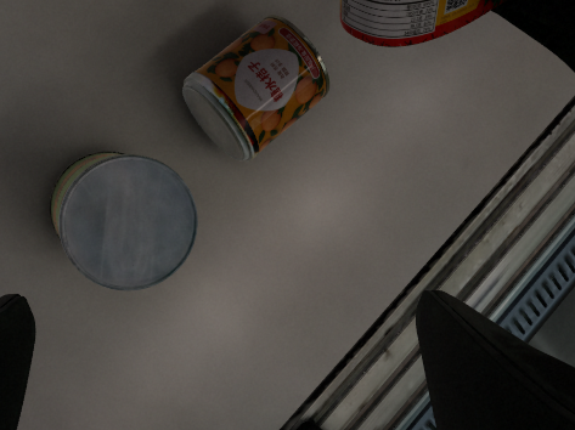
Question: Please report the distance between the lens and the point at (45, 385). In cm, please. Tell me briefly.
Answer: The depth of the point at (45, 385) is 42.9 centimeters.

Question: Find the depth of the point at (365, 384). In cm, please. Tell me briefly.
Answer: The estimated depth of the point at (365, 384) from the camera is 53.4 centimeters.

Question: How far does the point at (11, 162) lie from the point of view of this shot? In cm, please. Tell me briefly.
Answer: Seen from the camera, the point at (11, 162) lies at a depth of 40.5 centimeters.

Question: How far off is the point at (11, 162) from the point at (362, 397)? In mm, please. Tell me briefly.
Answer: The distance from the point at (362, 397) to the point at (11, 162) is 327 millimeters.

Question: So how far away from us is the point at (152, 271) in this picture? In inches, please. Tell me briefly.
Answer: From where the picture was taken, the point at (152, 271) is about 14.3 inches away.

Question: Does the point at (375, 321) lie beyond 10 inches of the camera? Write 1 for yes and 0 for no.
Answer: 1

